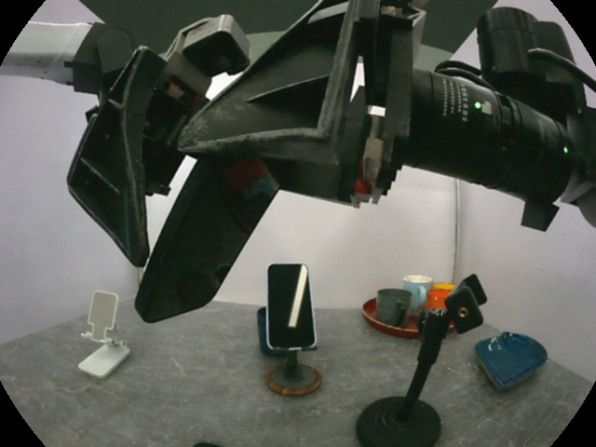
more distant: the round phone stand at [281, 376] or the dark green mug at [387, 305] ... The dark green mug
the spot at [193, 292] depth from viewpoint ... 14 centimetres
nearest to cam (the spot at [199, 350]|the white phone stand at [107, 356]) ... The white phone stand at [107, 356]
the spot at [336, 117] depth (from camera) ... 6 centimetres
